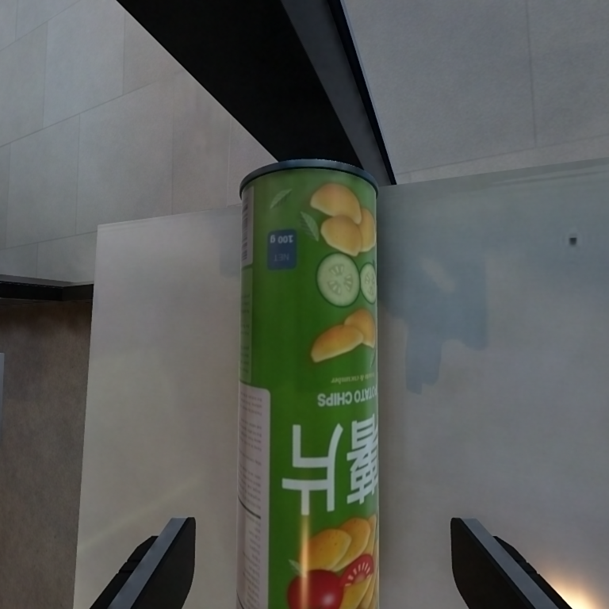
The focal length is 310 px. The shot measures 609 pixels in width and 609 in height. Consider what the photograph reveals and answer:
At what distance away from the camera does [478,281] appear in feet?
0.52

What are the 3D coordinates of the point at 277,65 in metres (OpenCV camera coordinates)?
(-0.012, -0.101, 0.133)

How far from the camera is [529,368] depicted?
14.9 centimetres

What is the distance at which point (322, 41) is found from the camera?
0.15 meters

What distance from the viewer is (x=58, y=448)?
4.751 ft

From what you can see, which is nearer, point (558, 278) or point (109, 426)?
point (558, 278)

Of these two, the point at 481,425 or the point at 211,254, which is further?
the point at 211,254

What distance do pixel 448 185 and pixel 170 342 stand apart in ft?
0.70

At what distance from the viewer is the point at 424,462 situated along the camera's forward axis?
165 millimetres

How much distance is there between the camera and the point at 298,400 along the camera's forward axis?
0.401ft

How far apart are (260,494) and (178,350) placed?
0.14 metres

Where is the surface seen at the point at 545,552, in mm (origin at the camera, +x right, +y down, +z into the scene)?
(110, 113, 143)

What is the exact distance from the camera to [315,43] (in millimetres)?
138

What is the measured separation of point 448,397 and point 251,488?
0.10m

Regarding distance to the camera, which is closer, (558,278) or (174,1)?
(174,1)

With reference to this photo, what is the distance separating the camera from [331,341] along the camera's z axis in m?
0.12

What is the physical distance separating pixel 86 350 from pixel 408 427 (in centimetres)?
161.4
